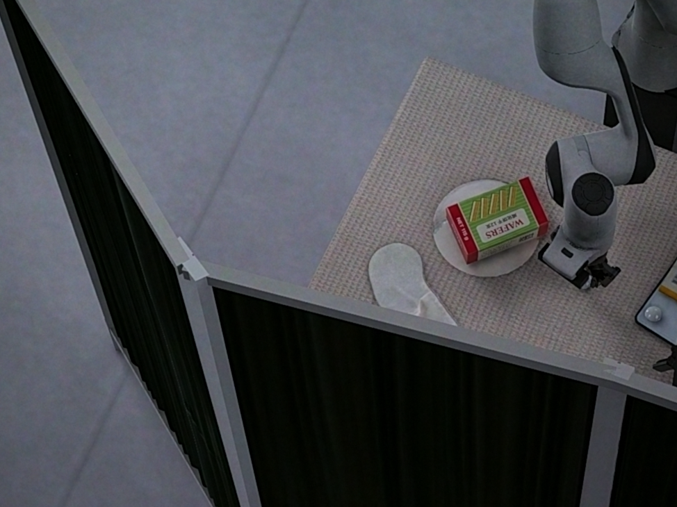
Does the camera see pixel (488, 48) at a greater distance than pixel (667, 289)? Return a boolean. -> True
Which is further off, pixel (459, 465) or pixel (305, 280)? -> Pixel (305, 280).
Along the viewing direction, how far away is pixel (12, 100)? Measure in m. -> 5.51 m.
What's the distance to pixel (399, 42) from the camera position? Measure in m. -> 5.53 m.
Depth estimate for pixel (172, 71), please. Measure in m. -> 5.52 m.
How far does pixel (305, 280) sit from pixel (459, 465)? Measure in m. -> 1.49 m.
